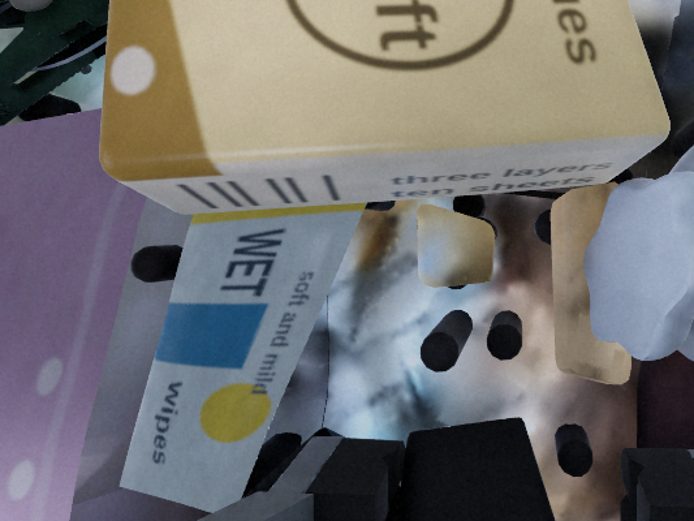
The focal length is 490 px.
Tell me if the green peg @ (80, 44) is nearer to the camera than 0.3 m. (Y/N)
Y

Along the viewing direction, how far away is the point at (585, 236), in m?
roughly 0.080 m

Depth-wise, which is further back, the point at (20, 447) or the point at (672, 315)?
the point at (20, 447)

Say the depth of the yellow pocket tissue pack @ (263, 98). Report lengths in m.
roughly 0.067 m

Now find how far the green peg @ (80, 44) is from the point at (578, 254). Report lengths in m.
roughly 0.103 m

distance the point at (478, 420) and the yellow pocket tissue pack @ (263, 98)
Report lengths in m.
roughly 0.081 m

